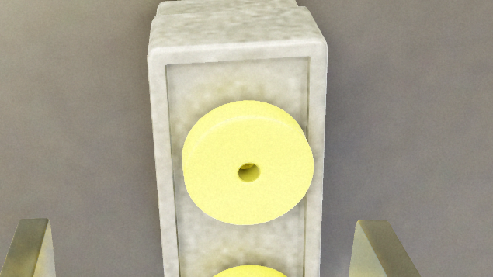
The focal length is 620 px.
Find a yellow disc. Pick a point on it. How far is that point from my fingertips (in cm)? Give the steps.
Where the fingertips would meet: pixel (203, 232), depth ≈ 14.9 cm
Yellow disc: pixel (223, 171), depth ≈ 17.1 cm
Forward = object depth - fingertip depth = 17.1 - 14.9 = 2.2 cm
Right of the fingertips ≈ 0.7 cm
Down from the fingertips ≈ -1.1 cm
Straight-line distance = √(forward² + right² + down²) = √(2.2² + 0.7² + (-1.1)²) = 2.6 cm
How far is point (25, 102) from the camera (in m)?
0.237
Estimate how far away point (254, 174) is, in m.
0.174
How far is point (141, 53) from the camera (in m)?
0.229
